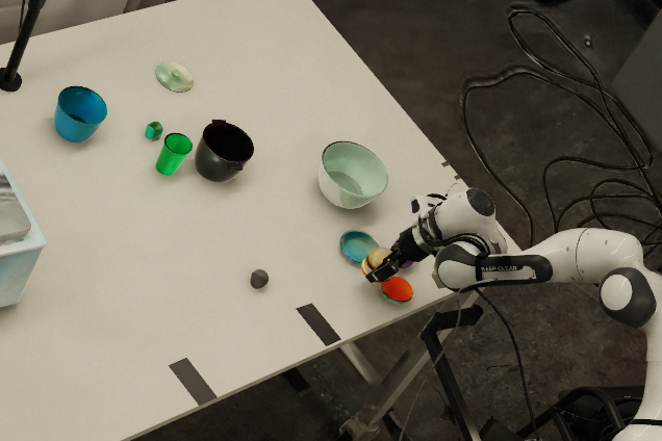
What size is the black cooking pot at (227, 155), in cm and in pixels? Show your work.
Physical size ≈ 13.8 cm
Edge pixels: (204, 177), (238, 127)
Size in the image = √((238 - 204)² + (177 - 127)²) = 60 px
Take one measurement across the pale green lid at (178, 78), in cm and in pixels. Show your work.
Physical size ≈ 9.1 cm
Edge pixels: (156, 67), (192, 86)
Size in the image = √((192 - 156)² + (86 - 67)²) = 41 px
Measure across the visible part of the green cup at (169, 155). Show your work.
Physical size ≈ 9.7 cm
Edge pixels: (159, 172), (184, 135)
Size in the image = √((184 - 159)² + (172 - 135)²) = 45 px
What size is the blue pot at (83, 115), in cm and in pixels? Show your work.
Physical size ≈ 12.2 cm
Edge pixels: (65, 139), (90, 89)
Size in the image = √((90 - 65)² + (139 - 89)²) = 56 px
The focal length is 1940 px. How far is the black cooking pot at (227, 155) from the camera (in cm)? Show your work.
Depth = focal length × physical size / size in the image = 1940 × 13.8 / 60 = 446.2 cm
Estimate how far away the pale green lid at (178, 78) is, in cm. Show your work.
Depth = focal length × physical size / size in the image = 1940 × 9.1 / 41 = 430.6 cm
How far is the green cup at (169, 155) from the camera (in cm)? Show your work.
Depth = focal length × physical size / size in the image = 1940 × 9.7 / 45 = 418.2 cm
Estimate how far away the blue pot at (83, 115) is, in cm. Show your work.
Depth = focal length × physical size / size in the image = 1940 × 12.2 / 56 = 422.6 cm
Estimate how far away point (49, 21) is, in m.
4.53
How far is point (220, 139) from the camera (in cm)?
429.9
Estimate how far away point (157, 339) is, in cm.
392.1
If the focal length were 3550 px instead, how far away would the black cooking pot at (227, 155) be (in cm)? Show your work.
Depth = focal length × physical size / size in the image = 3550 × 13.8 / 60 = 816.5 cm
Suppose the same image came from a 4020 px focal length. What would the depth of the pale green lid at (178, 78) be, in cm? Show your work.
Depth = focal length × physical size / size in the image = 4020 × 9.1 / 41 = 892.2 cm
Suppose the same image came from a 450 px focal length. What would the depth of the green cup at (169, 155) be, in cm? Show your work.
Depth = focal length × physical size / size in the image = 450 × 9.7 / 45 = 97.0 cm
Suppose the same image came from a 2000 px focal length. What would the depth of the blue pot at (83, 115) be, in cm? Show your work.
Depth = focal length × physical size / size in the image = 2000 × 12.2 / 56 = 435.7 cm
